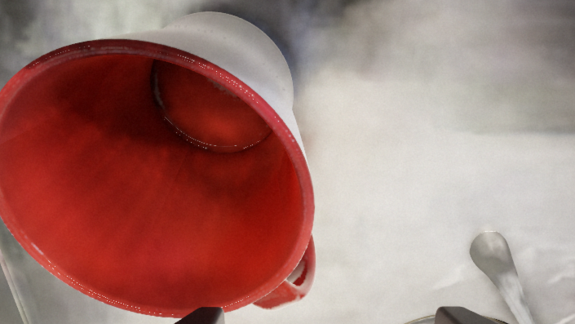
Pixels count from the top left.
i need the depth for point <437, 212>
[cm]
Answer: 24.2 cm
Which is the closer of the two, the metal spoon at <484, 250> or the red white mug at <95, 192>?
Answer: The red white mug
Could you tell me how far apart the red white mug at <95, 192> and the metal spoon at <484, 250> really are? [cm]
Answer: 20.9 cm
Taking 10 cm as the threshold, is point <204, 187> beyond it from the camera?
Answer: Yes
